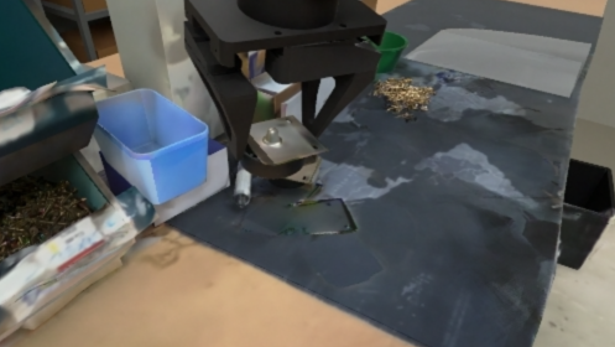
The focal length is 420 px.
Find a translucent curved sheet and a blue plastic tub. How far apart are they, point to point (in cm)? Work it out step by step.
Translucent curved sheet: pixel (559, 77), depth ≈ 68.8 cm
Blue plastic tub: pixel (141, 143), depth ≈ 41.5 cm
Gap across the image ≈ 60.1 cm
Depth gap = 68.8 - 41.5 = 27.3 cm
Distance = sqrt(gap across the image^2 + depth gap^2) = sqrt(60.1^2 + 27.3^2) = 66.0 cm
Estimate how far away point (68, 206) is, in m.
0.325
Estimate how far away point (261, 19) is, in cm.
21.7
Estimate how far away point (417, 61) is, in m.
0.791
